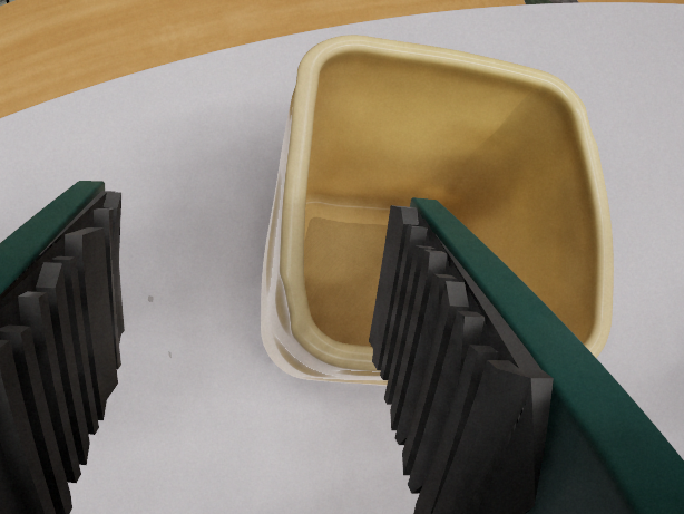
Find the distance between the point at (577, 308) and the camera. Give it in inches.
5.2 inches.

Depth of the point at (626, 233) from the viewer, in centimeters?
26.0 centimeters.

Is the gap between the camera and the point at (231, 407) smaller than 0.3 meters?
Yes.

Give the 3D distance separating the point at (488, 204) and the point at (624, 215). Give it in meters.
0.116 meters.

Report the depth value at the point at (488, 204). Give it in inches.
7.8 inches.

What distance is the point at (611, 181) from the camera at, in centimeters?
26.6 centimeters.

